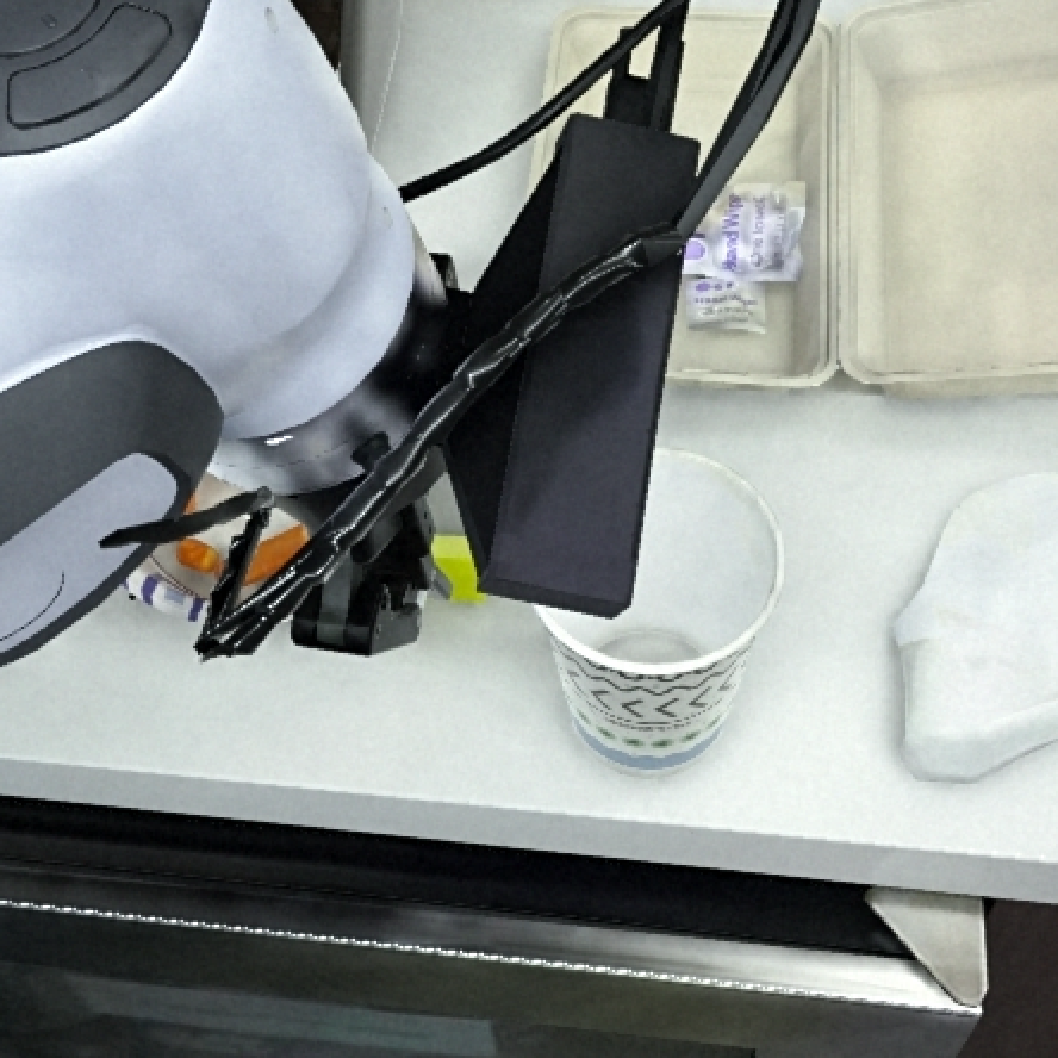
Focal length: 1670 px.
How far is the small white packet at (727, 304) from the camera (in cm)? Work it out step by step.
Real span ≈ 3.5 cm
Edges: (686, 303), (764, 305)
Span in pixels = √((764 - 686)² + (305 - 303)²) = 78 px
Depth = focal length × real span / span in pixels = 1670 × 3.5 / 78 = 74.9 cm
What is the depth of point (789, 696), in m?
0.654
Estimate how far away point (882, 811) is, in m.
0.625
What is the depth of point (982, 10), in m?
0.799
